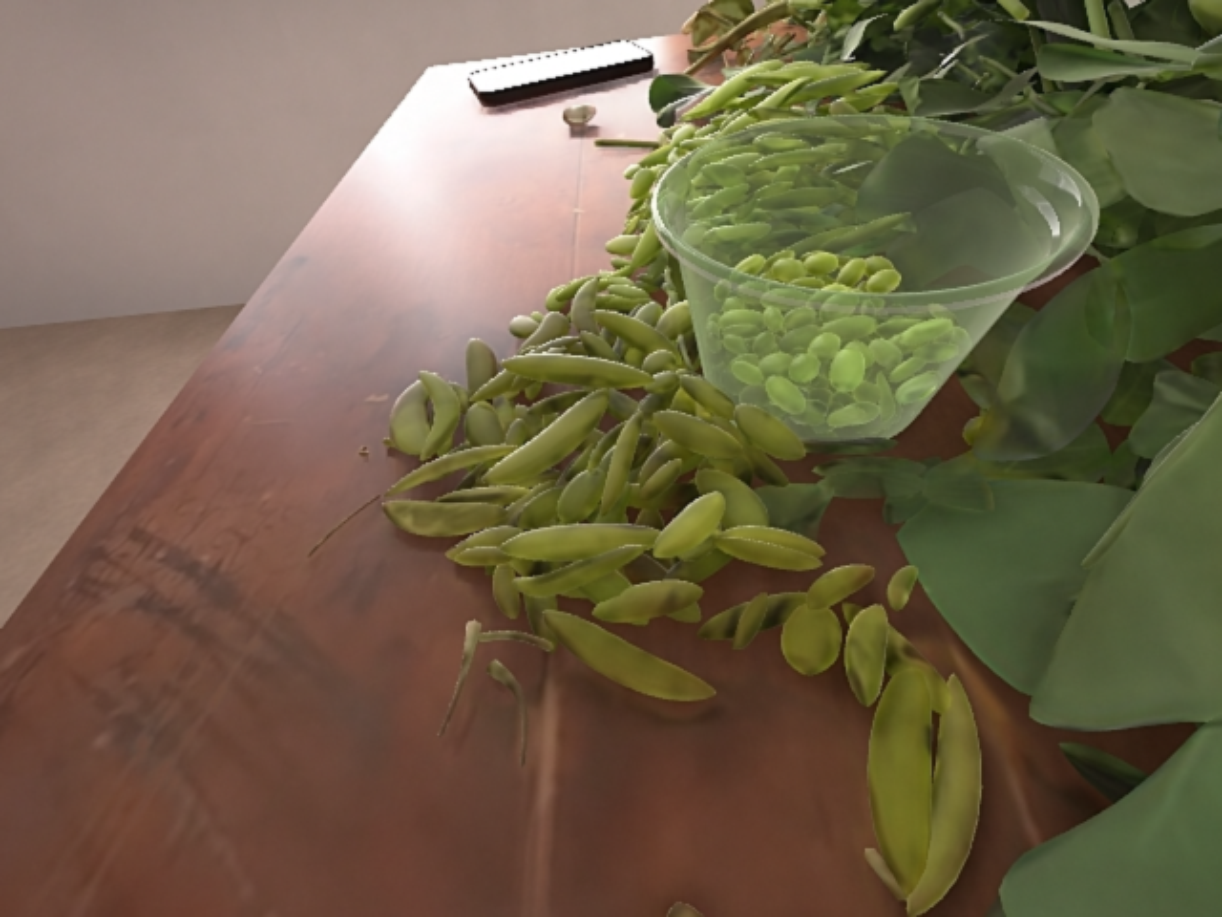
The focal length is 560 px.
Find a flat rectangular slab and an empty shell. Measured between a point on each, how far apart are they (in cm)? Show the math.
Flat rectangular slab: at (583, 69), depth ~ 48.6 cm
Empty shell: at (946, 795), depth ~ 11.8 cm
Gap in the image plane ~ 41.9 cm
Depth gap = 48.6 - 11.8 = 36.8 cm
Total distance = sqrt(gap in the image plane**2 + depth gap**2) = sqrt(41.9**2 + 36.8**2) = 55.8 cm
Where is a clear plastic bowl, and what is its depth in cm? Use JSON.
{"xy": [831, 170], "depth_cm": 20.2}
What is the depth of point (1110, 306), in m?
0.16
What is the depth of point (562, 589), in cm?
13.8
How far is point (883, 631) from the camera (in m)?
0.14
